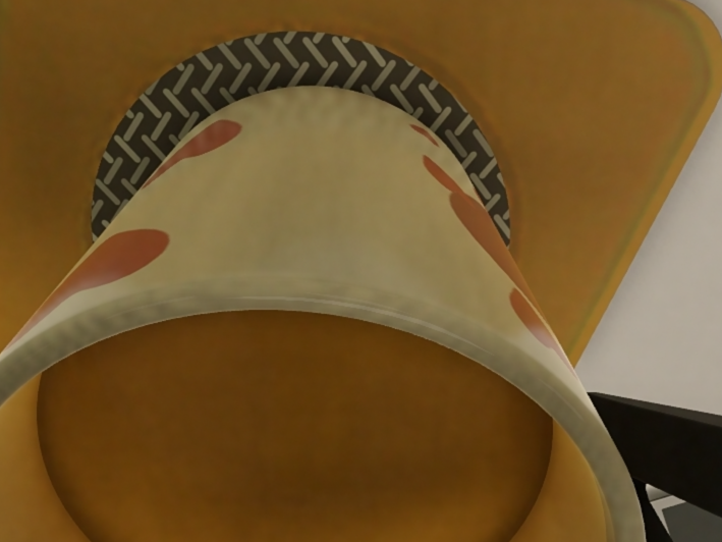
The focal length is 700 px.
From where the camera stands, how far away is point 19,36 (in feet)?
0.47

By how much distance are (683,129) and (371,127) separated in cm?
7.7

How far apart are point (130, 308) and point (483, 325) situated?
0.03 metres

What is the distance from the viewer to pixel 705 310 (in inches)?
7.10

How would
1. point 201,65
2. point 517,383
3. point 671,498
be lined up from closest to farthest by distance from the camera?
1. point 517,383
2. point 201,65
3. point 671,498

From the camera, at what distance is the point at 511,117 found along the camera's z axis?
6.07 inches

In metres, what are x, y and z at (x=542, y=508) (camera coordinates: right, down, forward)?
(0.027, 0.035, 0.105)

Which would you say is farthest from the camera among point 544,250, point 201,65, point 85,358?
point 544,250

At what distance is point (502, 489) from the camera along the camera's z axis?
108mm

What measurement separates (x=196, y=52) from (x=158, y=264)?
9.1cm

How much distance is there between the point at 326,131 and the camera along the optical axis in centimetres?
11.2

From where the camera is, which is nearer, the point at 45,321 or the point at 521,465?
the point at 45,321

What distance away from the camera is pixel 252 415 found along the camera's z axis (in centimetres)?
10.1

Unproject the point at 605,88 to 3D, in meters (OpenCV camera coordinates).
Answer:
(0.052, -0.039, 0.152)

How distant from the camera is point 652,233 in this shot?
0.17m

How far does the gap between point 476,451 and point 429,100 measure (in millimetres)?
79

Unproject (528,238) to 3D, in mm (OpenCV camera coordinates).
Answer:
(39, -8, 167)

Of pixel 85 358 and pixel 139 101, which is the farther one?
pixel 139 101

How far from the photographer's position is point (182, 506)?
108 mm

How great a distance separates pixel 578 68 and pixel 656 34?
1.6cm

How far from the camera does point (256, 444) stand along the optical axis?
103mm

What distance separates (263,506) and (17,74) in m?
0.10

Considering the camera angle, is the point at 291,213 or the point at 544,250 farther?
the point at 544,250
